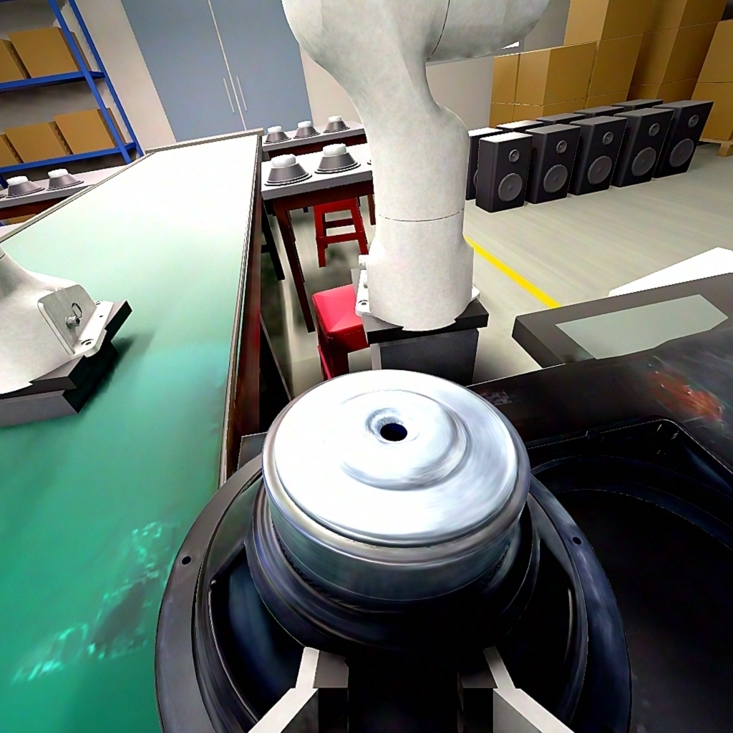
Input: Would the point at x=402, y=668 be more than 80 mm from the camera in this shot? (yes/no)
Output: yes
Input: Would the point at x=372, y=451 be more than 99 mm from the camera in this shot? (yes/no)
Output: yes
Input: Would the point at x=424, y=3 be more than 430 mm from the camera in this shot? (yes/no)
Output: no
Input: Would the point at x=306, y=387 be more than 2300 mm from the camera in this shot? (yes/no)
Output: no
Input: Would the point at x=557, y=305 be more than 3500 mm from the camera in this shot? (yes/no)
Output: no
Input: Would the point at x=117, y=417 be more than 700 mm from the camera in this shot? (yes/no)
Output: no
